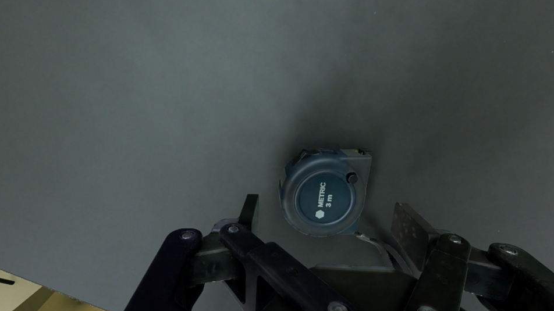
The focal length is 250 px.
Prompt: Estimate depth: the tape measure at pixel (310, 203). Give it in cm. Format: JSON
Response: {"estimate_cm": 16.5}

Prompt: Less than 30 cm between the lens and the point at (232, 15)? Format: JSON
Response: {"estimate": true}

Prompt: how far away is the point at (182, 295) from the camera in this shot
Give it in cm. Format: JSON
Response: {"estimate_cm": 8.5}

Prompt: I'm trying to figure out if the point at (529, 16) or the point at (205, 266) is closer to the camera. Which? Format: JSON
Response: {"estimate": "point at (205, 266)"}

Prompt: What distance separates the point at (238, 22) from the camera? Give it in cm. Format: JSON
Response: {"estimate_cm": 16.6}

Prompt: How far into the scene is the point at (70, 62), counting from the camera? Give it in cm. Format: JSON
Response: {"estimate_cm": 17.6}

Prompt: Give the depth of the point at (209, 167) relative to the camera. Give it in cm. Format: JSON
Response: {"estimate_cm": 19.4}

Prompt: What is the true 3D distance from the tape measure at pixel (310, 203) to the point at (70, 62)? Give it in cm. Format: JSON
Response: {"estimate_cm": 19.3}

